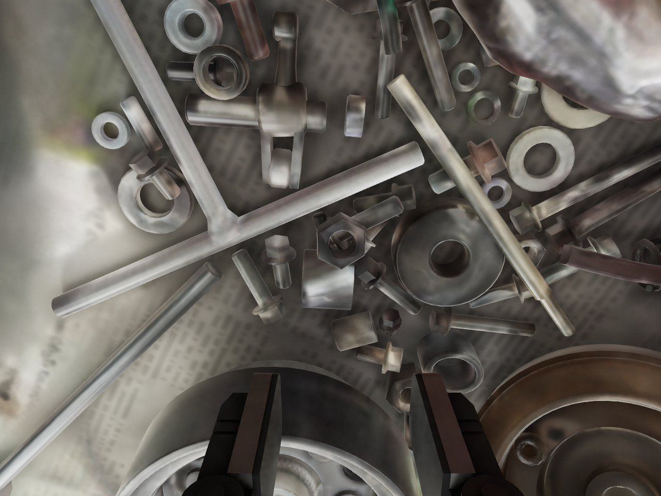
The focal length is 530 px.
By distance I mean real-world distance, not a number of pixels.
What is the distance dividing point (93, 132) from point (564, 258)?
16.0cm

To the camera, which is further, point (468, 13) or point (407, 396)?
point (407, 396)

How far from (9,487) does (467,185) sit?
23.5 cm

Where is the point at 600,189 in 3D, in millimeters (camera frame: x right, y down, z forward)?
(94, -20, 182)

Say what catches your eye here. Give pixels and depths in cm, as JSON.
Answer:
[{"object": "chain guide roller", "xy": [441, 222], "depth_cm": 18.2}]

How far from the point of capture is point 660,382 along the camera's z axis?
0.172 metres

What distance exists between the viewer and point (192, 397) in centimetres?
18.2

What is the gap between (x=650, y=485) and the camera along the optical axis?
0.188m

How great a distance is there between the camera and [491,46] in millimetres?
153

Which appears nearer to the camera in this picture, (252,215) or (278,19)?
(278,19)

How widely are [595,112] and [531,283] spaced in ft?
0.201

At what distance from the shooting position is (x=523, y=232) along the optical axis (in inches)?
7.34

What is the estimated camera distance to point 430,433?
0.118 metres

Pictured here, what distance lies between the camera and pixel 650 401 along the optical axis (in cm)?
17.2

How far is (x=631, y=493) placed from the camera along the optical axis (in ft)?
0.701

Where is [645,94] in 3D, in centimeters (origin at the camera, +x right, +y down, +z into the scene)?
(8.9, -4.3, 14.9)

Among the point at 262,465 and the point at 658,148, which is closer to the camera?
the point at 262,465

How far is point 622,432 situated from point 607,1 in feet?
0.492
